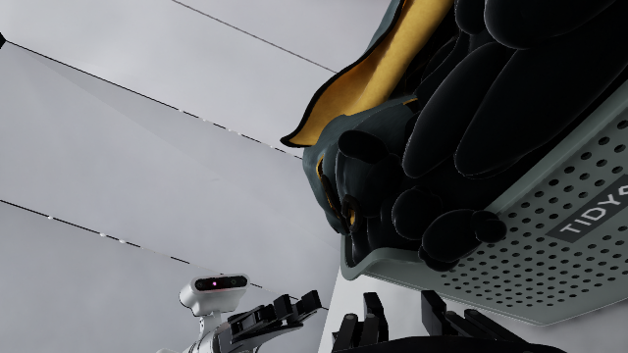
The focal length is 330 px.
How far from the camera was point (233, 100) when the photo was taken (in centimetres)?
87.9

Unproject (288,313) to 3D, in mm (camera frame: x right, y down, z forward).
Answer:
(-23, 127, 307)

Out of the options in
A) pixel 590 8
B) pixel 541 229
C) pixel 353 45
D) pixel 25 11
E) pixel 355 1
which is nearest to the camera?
pixel 590 8

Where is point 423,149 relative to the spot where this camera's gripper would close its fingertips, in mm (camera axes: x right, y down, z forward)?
(22, -90, 27)

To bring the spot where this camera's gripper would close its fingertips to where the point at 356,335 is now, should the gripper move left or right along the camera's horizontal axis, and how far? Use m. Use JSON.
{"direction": "left", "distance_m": 0.027}

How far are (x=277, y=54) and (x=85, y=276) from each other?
0.695m

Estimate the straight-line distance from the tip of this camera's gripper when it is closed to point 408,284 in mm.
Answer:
114

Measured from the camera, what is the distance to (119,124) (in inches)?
36.89

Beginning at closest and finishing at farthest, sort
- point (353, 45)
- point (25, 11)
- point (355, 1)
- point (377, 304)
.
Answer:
point (377, 304)
point (355, 1)
point (353, 45)
point (25, 11)

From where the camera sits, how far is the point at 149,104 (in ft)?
3.206

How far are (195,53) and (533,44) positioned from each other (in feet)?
2.457

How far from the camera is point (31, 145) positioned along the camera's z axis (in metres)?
0.871

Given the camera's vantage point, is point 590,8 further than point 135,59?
No

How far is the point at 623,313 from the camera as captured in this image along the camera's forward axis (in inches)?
10.09

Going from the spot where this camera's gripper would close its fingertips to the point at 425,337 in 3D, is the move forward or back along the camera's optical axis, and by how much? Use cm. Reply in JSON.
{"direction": "back", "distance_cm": 5.4}

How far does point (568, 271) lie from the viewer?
0.784ft

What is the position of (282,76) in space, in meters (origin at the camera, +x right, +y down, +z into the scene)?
(-0.072, -0.226, 0.753)

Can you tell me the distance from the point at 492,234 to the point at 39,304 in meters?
0.949

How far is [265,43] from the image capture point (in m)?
0.682

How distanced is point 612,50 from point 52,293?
3.328 feet

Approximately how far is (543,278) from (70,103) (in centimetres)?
111.8

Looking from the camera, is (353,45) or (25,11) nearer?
(353,45)

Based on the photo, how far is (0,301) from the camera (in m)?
0.732

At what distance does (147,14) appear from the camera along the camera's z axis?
700 millimetres

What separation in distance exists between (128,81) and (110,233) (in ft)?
1.392

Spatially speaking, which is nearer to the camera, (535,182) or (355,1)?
(535,182)

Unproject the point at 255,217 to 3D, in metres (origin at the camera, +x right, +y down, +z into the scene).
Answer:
(-0.168, 0.117, 0.958)
